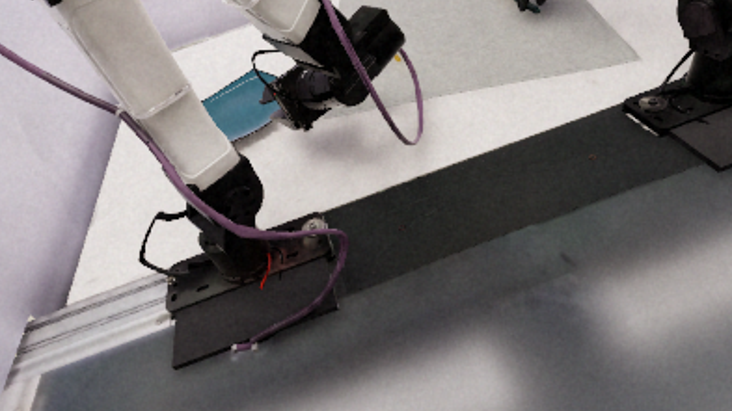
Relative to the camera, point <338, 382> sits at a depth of 41.9 centimeters.
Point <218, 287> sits 50.9 centimeters from the camera.
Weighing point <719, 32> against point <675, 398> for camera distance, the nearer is point <675, 398>.
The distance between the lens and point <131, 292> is 56.8 centimeters.
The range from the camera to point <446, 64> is 73.3 centimeters.
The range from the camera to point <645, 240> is 43.7 centimeters.
